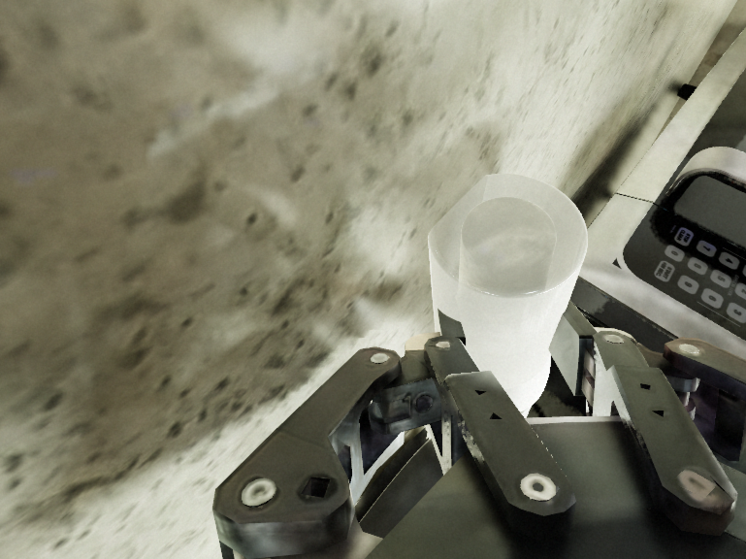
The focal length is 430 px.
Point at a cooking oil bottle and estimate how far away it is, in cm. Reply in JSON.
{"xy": [533, 271], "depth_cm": 12.5}
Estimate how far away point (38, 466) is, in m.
0.064
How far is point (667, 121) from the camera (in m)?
0.655
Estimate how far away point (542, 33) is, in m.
0.124
